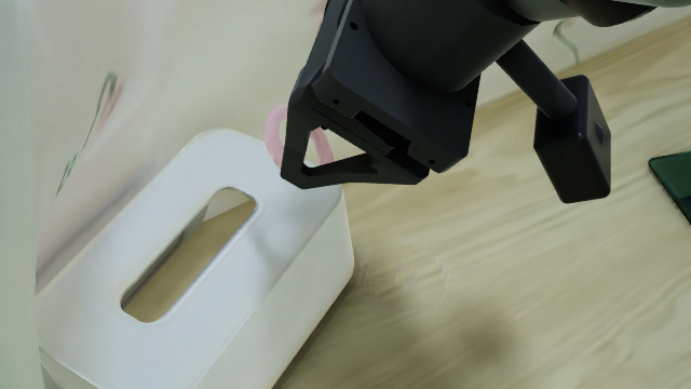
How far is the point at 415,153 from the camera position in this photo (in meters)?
0.288

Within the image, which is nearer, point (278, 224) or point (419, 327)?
point (278, 224)

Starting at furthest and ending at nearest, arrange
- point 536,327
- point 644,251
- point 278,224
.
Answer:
1. point 644,251
2. point 536,327
3. point 278,224

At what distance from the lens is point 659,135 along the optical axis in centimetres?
57.0

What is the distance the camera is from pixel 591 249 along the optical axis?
50.8cm

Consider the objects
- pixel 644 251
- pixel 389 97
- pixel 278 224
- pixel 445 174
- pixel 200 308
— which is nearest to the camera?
pixel 389 97

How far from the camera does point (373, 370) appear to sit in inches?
18.14

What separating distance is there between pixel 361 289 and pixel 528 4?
0.277 meters

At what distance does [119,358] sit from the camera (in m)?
0.385

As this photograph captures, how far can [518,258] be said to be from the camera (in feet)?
1.661

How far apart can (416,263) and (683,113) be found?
25.5 centimetres

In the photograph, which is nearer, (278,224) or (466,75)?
(466,75)

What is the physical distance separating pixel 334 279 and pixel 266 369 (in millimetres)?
74

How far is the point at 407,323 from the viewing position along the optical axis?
1.574 ft

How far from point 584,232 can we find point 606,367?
0.335ft

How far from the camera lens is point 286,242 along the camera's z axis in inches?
16.74

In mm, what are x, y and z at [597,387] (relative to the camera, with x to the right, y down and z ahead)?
(151, 115, 445)

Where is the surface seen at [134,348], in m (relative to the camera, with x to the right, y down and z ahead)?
(-0.110, 0.080, 0.388)

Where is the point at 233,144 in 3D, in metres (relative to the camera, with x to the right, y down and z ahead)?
(-0.072, -0.032, 0.478)

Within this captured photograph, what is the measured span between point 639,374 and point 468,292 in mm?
115

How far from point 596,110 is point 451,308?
19.5cm

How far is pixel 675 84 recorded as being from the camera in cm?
60.4

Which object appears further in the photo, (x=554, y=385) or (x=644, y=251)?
(x=644, y=251)
